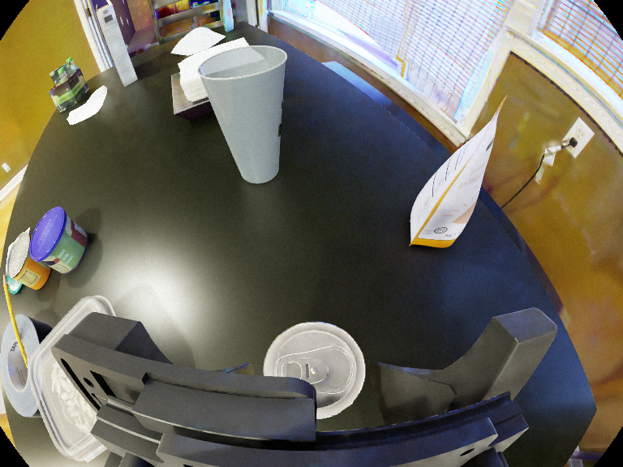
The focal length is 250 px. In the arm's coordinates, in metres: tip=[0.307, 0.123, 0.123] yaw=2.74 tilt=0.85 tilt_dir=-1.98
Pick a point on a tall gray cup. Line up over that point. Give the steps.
Tall gray cup: at (247, 70)
Where the gripper would land: (309, 367)
Offset right in the image ≈ -0.078 m
Offset up in the image ≈ 0.309 m
Image right, in the arm's axes = (cos(yaw), sin(yaw)) = (cos(2.74), sin(2.74)) = (-0.920, 0.391)
Image up, in the arm's axes = (-sin(yaw), cos(yaw)) = (-0.391, -0.920)
Move = offset right · image right + offset up · image up = -0.078 · (-0.920, 0.391) + 0.309 · (-0.391, -0.920) = (-0.049, -0.315) m
Target = tip + move = (0.307, 0.123) + (-0.049, -0.315) = (0.258, -0.192) m
Distance to move = √((-0.049)² + (-0.315)²) = 0.319 m
Lined up to begin with (within 0.02 m)? 0.319 ≥ 0.02, so no
